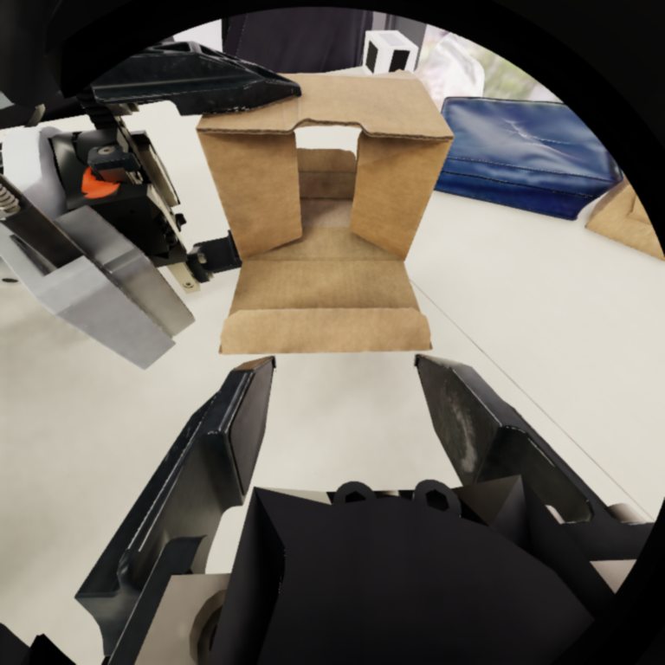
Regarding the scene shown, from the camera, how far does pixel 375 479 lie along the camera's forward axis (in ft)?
0.592

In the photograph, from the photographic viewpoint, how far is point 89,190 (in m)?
0.099

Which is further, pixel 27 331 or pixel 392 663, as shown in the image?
pixel 27 331

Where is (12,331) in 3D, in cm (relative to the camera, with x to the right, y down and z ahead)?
(-29.1, -0.1, 22.9)

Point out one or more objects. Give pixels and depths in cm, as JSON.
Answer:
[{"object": "small cardboard box", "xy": [327, 265], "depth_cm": 15.4}]

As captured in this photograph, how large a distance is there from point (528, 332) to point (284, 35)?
0.833 metres

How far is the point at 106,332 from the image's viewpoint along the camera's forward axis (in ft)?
0.264

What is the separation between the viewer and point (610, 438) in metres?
0.200

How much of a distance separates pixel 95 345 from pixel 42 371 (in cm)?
4.1

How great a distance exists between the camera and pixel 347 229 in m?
0.172

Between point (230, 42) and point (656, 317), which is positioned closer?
point (656, 317)

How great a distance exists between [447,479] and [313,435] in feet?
0.335

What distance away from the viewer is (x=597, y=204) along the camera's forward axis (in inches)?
13.53

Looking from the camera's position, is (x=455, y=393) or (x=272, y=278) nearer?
(x=455, y=393)

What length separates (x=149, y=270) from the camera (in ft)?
0.270

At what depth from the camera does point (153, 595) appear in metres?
0.030

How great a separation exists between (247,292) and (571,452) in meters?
0.263

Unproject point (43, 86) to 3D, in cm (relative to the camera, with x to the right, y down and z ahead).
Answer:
(-1.2, -1.0, 1.0)
